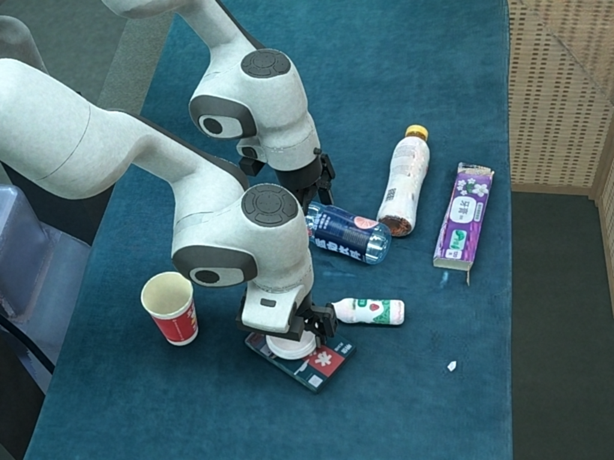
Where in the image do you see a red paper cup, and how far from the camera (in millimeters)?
(172, 309), 1409 millimeters

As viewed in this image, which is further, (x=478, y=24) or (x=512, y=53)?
(x=512, y=53)

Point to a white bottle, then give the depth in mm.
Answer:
(406, 191), 1471 mm

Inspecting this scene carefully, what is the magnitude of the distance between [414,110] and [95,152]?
0.844 meters

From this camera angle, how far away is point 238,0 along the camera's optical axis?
1905 millimetres

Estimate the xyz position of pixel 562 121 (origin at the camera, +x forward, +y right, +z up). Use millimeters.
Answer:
(2182, 639, 273)

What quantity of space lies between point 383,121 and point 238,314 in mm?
606

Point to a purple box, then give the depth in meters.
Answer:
(452, 247), 1.430 meters

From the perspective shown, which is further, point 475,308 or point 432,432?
point 475,308

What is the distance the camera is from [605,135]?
220.1cm

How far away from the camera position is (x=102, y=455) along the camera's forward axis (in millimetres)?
1296

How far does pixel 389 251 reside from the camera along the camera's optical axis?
4.833 ft

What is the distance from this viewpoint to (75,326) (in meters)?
1.436

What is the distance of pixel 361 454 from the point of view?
4.146 feet

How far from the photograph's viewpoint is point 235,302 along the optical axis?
143.8cm

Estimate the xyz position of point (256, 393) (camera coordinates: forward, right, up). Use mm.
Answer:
(1336, -78, -252)

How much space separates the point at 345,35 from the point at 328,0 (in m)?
0.118

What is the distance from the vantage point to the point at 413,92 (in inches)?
66.65

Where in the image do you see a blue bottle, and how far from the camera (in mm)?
[323,227], 1438 mm

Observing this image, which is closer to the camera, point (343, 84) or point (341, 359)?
point (341, 359)

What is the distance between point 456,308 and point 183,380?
448 mm
